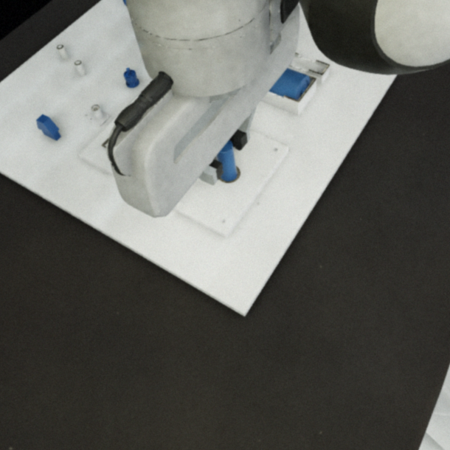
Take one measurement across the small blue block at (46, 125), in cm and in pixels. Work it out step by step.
Physical size ≈ 2.9 cm
Opposite edges: (38, 117), (59, 138)
Size in the image = √((59 − 38)² + (138 − 117)²) = 30 px
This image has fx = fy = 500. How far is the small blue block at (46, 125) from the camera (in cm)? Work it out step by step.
Depth = focal length × physical size / size in the image = 500 × 2.9 / 30 = 48.3 cm
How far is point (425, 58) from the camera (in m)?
0.218
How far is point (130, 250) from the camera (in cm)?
43.9
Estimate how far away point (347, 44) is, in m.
0.217
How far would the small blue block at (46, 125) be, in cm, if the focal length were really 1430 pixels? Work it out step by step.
Depth = focal length × physical size / size in the image = 1430 × 2.9 / 30 = 138.2 cm
